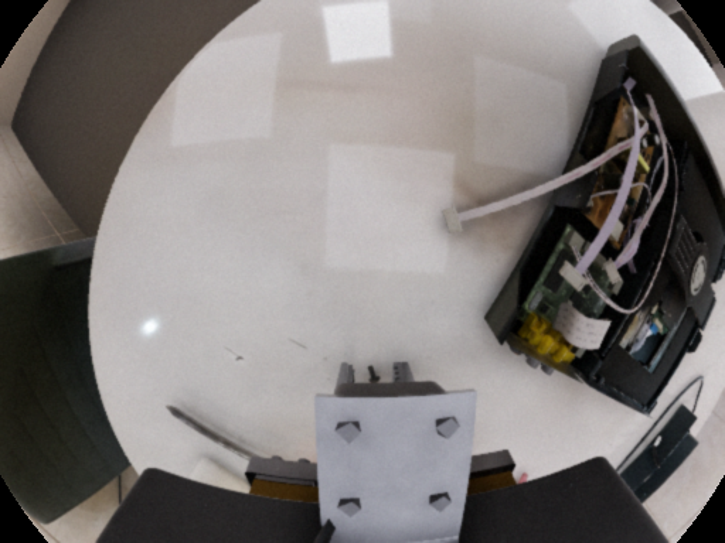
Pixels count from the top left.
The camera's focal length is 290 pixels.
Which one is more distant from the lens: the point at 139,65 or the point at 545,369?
The point at 139,65.

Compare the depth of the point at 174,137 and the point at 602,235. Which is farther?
The point at 174,137.

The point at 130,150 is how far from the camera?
4.5 inches.

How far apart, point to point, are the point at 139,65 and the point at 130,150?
48.0 inches.

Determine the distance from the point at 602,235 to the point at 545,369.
3.1 inches.

